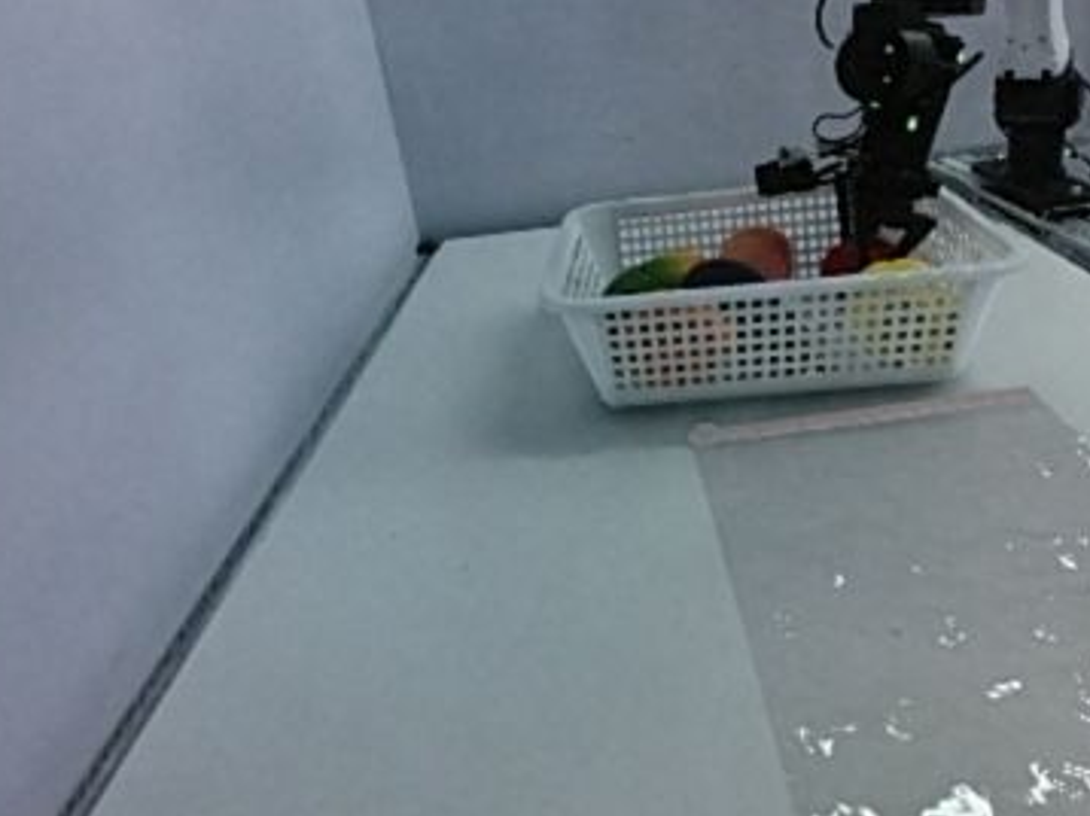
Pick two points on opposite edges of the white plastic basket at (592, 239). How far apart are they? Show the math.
Real size ≈ 32.1 cm
Edges: (545, 308), (1022, 269)
Apparent size = √((1022 - 545)² + (308 - 269)²) = 479 px
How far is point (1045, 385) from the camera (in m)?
0.56
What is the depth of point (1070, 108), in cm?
85.6
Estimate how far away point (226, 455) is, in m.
0.52
